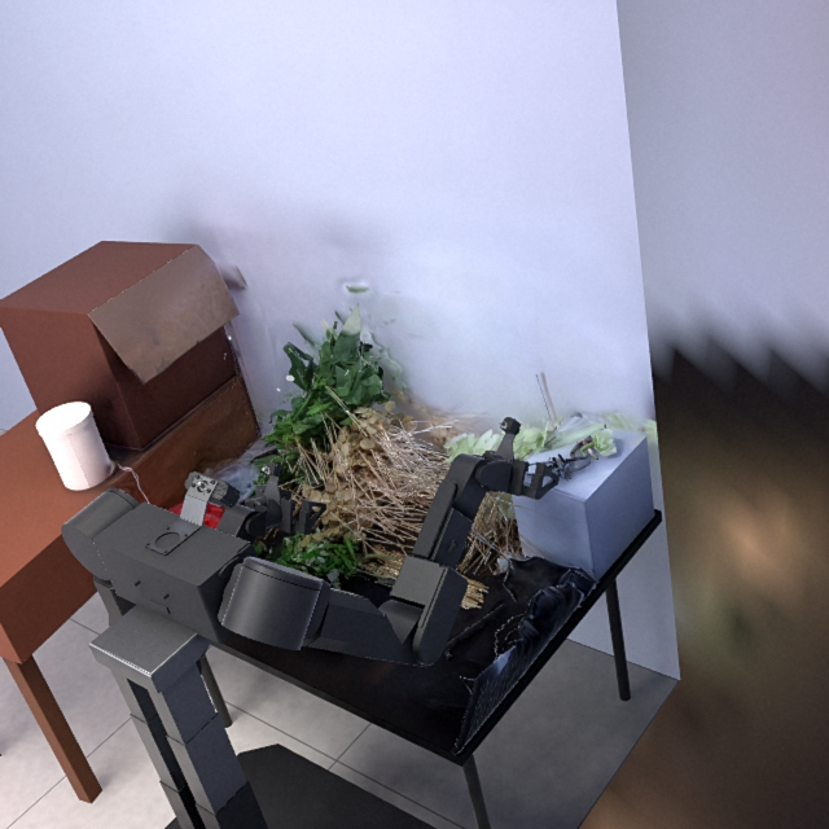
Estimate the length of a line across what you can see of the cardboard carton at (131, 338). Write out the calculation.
Actual size ≈ 56.1 cm
Endpoints: (31, 397), (226, 283)
Apparent size = √((226 - 31)² + (397 - 283)²) = 226 px
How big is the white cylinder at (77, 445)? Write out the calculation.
Actual size ≈ 20.3 cm
Endpoints: (58, 406), (96, 485)
Apparent size = √((96 - 58)² + (485 - 406)²) = 88 px
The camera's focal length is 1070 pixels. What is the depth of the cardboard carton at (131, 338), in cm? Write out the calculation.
Distance from the camera = focal length · actual size / apparent size = 1070 · 56.1 / 226 = 265.6 cm
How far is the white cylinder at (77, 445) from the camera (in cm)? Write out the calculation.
Distance from the camera = focal length · actual size / apparent size = 1070 · 20.3 / 88 = 246.8 cm
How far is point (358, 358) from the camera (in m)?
2.577
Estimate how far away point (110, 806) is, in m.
2.608
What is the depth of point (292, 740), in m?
2.673
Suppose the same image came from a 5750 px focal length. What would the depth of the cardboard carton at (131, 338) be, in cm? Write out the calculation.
Distance from the camera = focal length · actual size / apparent size = 5750 · 56.1 / 226 = 1427.3 cm
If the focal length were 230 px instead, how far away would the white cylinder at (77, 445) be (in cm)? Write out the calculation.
Distance from the camera = focal length · actual size / apparent size = 230 · 20.3 / 88 = 53.1 cm
